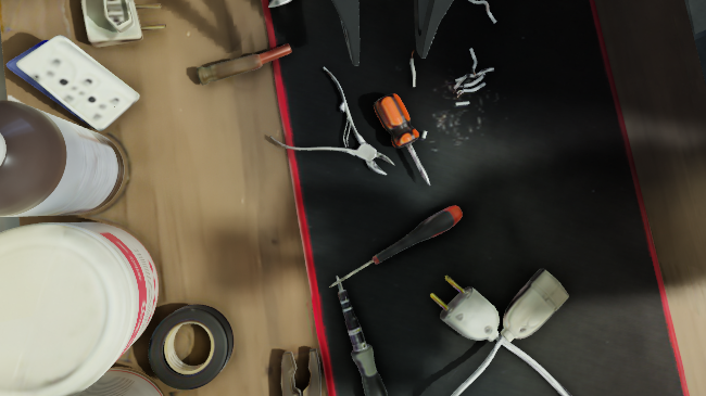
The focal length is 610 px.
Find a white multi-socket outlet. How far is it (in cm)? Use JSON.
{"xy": [68, 78], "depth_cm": 45.4}
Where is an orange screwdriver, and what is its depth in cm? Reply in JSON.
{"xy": [386, 106], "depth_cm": 50.3}
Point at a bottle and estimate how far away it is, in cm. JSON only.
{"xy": [13, 136], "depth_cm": 32.4}
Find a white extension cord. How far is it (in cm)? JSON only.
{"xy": [519, 317], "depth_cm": 49.1}
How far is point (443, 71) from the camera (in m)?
0.539
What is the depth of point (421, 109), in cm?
53.1
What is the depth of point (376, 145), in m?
0.519
